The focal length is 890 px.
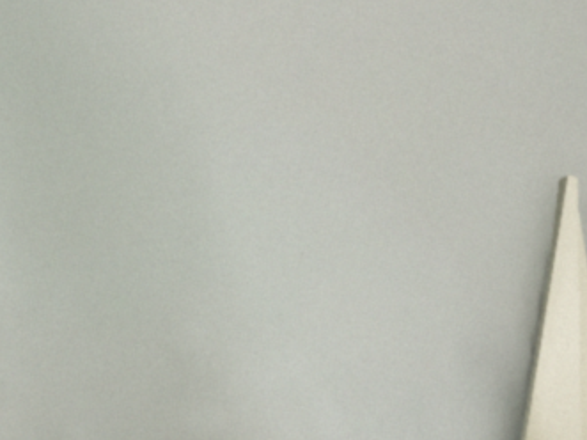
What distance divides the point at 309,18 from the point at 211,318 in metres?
0.061

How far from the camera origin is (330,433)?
16.0 centimetres

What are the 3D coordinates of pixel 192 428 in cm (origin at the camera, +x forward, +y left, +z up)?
(15.3, 1.7, -3.5)

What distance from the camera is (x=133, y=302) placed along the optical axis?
6.07 inches

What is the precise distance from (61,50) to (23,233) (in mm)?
34

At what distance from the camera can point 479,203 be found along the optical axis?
175mm

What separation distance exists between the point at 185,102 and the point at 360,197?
0.038 meters

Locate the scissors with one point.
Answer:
(570,378)

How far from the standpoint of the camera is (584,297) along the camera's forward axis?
0.175m

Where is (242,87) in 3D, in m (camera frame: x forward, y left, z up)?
(0.166, 0.010, 0.025)

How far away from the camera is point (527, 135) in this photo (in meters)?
0.181

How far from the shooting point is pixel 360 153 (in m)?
0.170

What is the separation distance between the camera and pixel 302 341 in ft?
0.528

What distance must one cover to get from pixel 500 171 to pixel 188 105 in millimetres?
64

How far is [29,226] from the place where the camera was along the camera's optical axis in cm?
15.1
